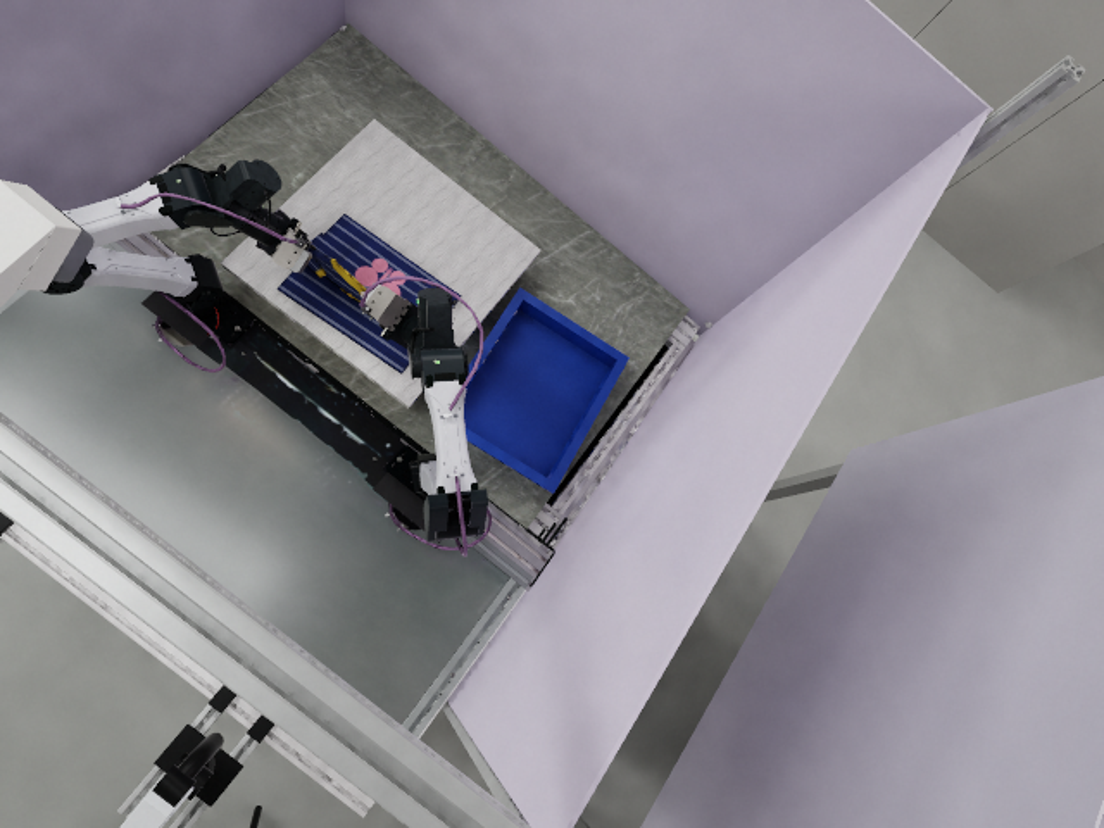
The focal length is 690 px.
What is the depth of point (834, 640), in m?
1.333
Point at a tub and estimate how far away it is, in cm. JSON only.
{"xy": [506, 418], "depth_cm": 155.0}
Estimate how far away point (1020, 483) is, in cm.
118.8
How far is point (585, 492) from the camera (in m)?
1.608
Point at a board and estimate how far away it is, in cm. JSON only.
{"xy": [476, 271], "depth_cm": 151.7}
